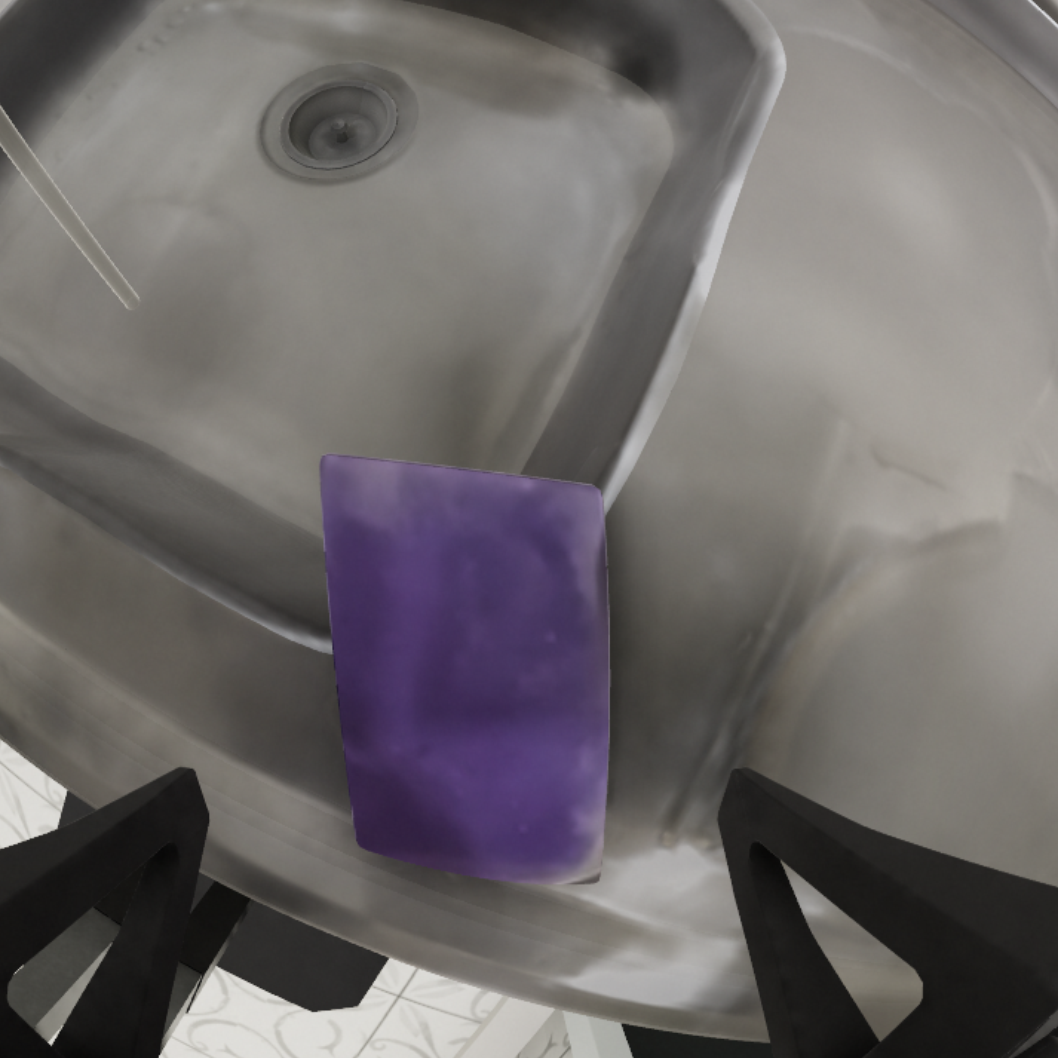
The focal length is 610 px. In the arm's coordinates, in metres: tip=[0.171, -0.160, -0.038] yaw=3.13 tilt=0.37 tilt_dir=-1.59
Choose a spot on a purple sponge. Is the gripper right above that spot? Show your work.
Purple sponge: pixel (471, 701)
Going straight down, the gripper lands at: (462, 727)
Error right in the picture ≈ 0.003 m
Error up in the picture ≈ 0.007 m
Picture right, in the arm's axes = (cos(yaw), sin(yaw)) = (cos(3.13), sin(3.13)) = (-1.000, 0.012)
Picture up, in the arm's axes = (-sin(yaw), cos(yaw)) = (-0.012, -1.000)
Move = error right × picture right + error up × picture up = 0.003 × (-1.000, 0.012) + 0.007 × (-0.012, -1.000) = (-0.003, -0.007) m
New position = tip + move = (0.171, -0.160) + (-0.003, -0.007) = (0.168, -0.167) m
Length of the move = √((-0.003)² + (-0.007)²) = 0.008 m
Lined up (within 0.02 m)? 0.008 < 0.02, so yes
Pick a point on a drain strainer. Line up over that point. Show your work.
Drain strainer: pixel (355, 110)
Going straight down, the gripper lands at: (462, 727)
Error right in the picture ≈ -0.069 m
Error up in the picture ≈ 0.313 m
Picture right, in the arm's axes = (cos(yaw), sin(yaw)) = (cos(3.13), sin(3.13)) = (-1.000, 0.012)
Picture up, in the arm's axes = (-sin(yaw), cos(yaw)) = (-0.012, -1.000)
Move = error right × picture right + error up × picture up = -0.069 × (-1.000, 0.012) + 0.313 × (-0.012, -1.000) = (0.065, -0.314) m
New position = tip + move = (0.171, -0.160) + (0.065, -0.314) = (0.236, -0.474) m
Length of the move = √(0.065² + (-0.314)²) = 0.321 m
Lined up before the move (within 0.02 m)? 0.321 ≥ 0.02, so no
